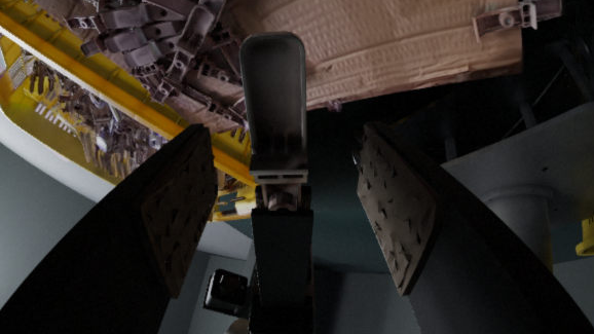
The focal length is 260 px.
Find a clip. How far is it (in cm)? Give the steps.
Position in the image: (271, 149)
Endpoints: (247, 121), (306, 120)
Size in pixels = sqrt((306 - 247)^2 + (121 - 120)^2) = 59 px
True size ≈ 2.0 cm
Depth = focal length * true size / size in pixels = 260 * 2.0 / 59 = 8.8 cm
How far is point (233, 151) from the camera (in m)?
0.45
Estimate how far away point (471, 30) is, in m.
0.14
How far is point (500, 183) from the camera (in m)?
0.34
